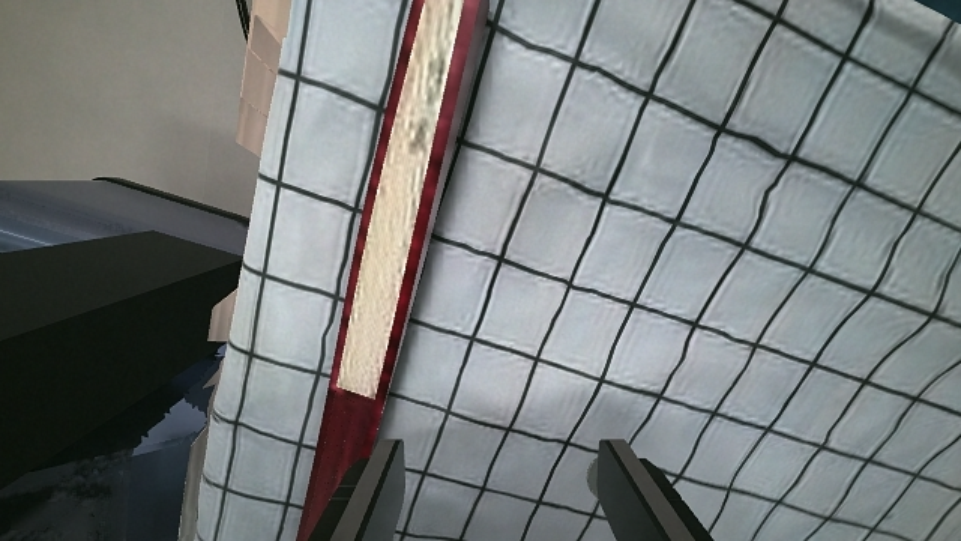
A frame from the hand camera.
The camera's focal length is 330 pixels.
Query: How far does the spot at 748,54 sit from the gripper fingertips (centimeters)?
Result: 19.7 centimeters.
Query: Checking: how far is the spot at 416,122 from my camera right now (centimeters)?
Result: 12.8 centimeters.
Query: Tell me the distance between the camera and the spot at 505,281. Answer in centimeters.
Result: 17.3 centimeters.
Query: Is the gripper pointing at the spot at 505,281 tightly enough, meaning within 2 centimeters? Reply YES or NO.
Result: NO.
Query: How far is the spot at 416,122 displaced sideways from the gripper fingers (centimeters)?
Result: 3.2 centimeters to the left.
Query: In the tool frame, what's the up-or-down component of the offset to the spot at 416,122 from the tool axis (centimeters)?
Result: 11.6 centimeters up.
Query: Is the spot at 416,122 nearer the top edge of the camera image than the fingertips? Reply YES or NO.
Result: YES.
